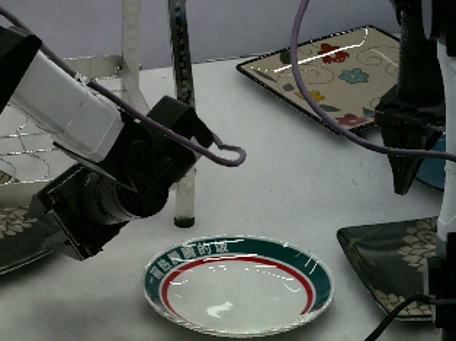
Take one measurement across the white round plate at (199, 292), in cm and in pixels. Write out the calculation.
Real size ≈ 20.5 cm
Edge pixels: (141, 285), (335, 285)
Apparent size = 335 − 141 = 194 px
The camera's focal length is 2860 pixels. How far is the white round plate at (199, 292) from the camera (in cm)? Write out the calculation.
Distance = focal length × real size / apparent size = 2860 × 20.5 / 194 = 302.2 cm
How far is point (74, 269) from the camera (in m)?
3.09
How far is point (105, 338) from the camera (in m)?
2.96
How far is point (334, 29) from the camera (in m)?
3.62
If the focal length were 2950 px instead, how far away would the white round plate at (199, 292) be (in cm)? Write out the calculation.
Distance = focal length × real size / apparent size = 2950 × 20.5 / 194 = 311.7 cm
